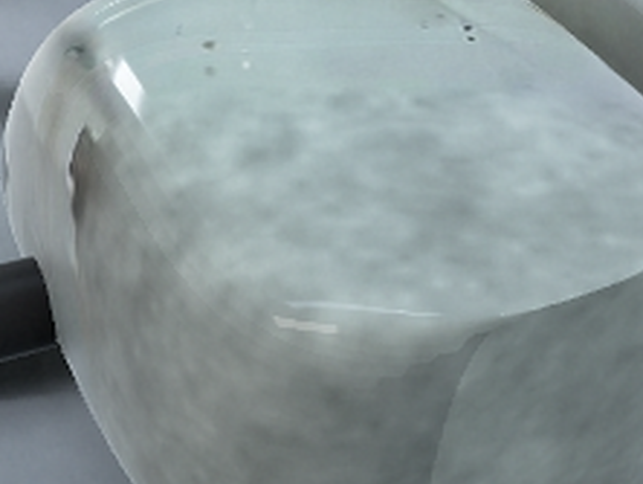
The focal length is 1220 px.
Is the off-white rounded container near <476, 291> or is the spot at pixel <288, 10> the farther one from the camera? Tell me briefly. the spot at pixel <288, 10>
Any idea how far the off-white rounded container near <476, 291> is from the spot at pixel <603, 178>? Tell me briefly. Estimated: 3.2 cm.
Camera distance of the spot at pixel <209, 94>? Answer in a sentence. The spot at pixel <209, 94> sits about 18.9 cm away.
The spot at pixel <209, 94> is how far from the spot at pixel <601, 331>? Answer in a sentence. That's roughly 6.9 cm.
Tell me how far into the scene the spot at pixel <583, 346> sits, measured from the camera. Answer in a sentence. It's about 16.5 cm away.
